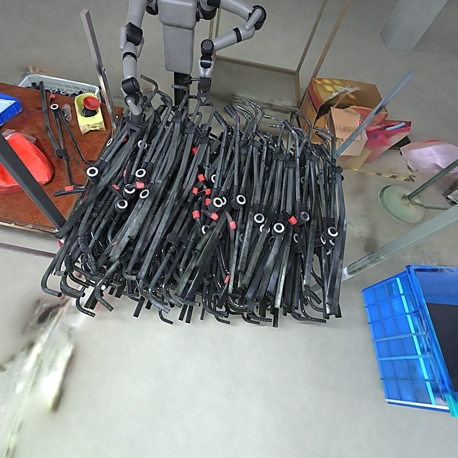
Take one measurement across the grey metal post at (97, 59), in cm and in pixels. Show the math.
Actual size ≈ 57.5 cm
Edges: (83, 9), (117, 127)
Size in the image = √((117 - 83)² + (127 - 9)²) = 123 px
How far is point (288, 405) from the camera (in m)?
1.63
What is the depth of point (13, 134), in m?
1.55
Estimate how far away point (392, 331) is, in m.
1.65
